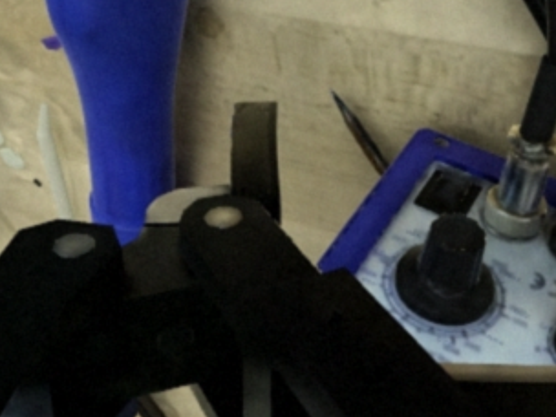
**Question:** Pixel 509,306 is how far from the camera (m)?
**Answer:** 0.25 m

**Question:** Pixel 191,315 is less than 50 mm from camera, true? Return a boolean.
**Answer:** false

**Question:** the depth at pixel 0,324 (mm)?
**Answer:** 100 mm

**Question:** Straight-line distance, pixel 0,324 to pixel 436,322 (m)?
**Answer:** 0.16 m

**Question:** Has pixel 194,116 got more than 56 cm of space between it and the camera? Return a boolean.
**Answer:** false

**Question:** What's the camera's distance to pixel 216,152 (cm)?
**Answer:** 37 cm

